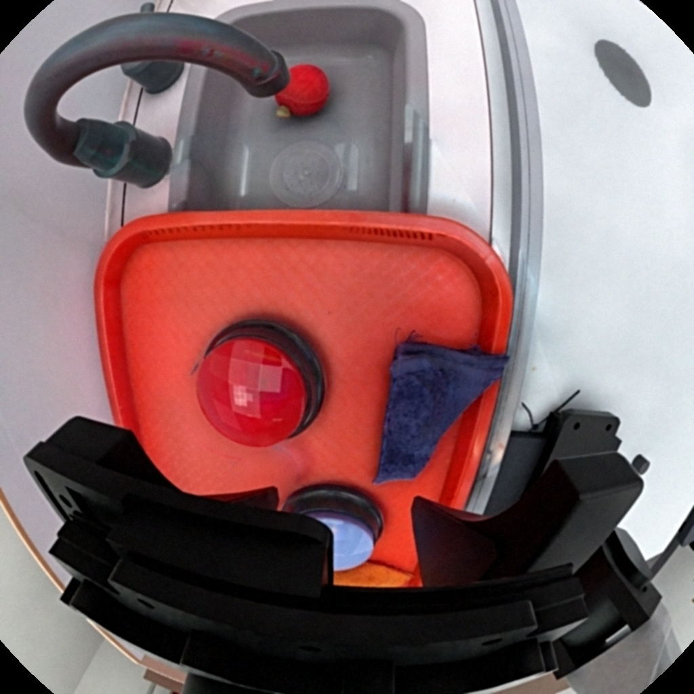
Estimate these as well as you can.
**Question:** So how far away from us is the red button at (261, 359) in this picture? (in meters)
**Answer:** 0.171

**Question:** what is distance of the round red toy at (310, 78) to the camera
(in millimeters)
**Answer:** 174

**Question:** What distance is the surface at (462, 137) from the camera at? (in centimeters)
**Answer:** 16.7

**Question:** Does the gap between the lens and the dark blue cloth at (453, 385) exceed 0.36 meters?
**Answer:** No

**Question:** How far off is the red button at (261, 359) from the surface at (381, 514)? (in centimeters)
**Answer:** 16.4

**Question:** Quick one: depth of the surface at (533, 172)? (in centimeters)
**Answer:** 15.7

